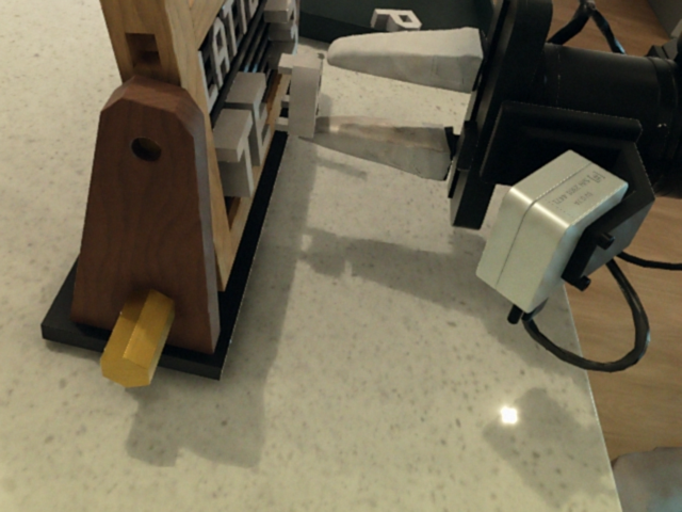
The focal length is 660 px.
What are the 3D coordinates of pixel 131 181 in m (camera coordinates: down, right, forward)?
(-0.022, -0.063, 0.197)

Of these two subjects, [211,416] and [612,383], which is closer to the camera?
[211,416]

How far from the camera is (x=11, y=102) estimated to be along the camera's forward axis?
338 mm

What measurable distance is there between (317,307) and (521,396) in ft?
0.329

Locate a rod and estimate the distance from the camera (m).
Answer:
(150, 314), 0.226 m

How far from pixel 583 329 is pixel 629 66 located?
52.73 inches

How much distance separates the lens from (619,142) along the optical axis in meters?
0.254

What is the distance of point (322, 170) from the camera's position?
36.5 centimetres

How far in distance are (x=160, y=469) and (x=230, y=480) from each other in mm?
25

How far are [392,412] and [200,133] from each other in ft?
0.475

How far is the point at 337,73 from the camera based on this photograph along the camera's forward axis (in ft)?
1.426

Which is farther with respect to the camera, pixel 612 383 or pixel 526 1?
pixel 612 383

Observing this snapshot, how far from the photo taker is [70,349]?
256 mm

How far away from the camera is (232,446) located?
0.247 m

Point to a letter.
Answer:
(299, 113)

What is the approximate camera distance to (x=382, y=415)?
272 mm

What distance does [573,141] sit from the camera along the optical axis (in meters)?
0.251

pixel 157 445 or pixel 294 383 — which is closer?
pixel 157 445

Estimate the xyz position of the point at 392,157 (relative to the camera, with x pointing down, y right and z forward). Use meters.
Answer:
(-0.044, 0.023, 0.292)
